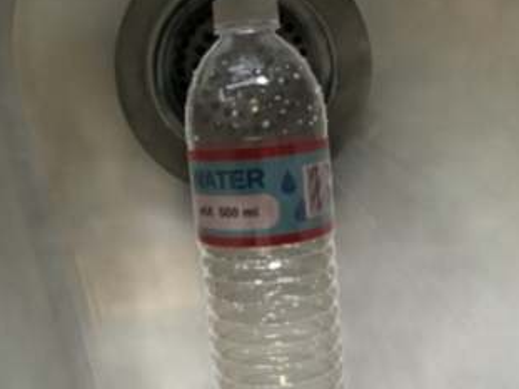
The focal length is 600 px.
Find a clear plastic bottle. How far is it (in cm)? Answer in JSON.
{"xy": [287, 272], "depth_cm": 24.5}
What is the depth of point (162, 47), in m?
0.285
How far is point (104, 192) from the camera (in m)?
0.293
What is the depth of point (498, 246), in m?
0.298
